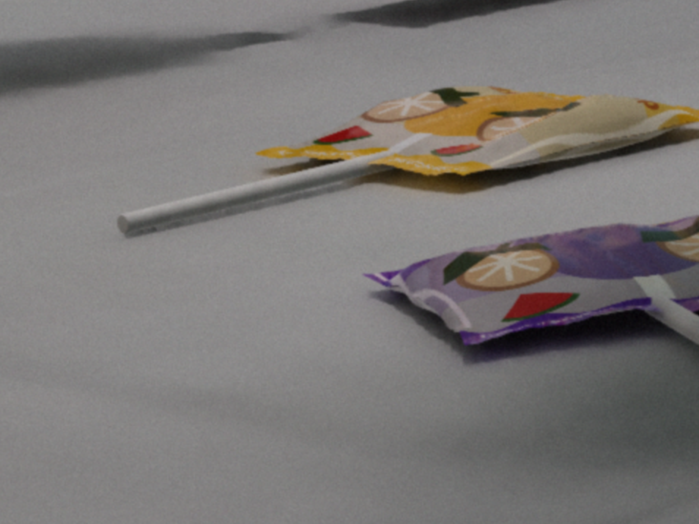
[request] The purple flat wrapped lollipop seen at (581, 258) and the orange flat wrapped lollipop seen at (449, 123): which is further from the camera?
[reply] The orange flat wrapped lollipop
[request] Using depth, how far is the orange flat wrapped lollipop seen at (449, 123) from the purple flat wrapped lollipop seen at (581, 258) in inches? A rough figure will do.
[reply] 6 inches
[request] So how far away from us is the point at (205, 457) in this picture in inches? A rough figure will do.
[reply] 21 inches
[request] Depth to the point at (289, 37), please. Measure in inches. A rough figure will do.
[reply] 36 inches
[request] The point at (440, 502) or the point at (551, 160), which one's closer?
[reply] The point at (440, 502)
[request] Length of the straight line joining the point at (289, 37) and the point at (440, 502) in inches? A rough figure will do.
[reply] 17 inches
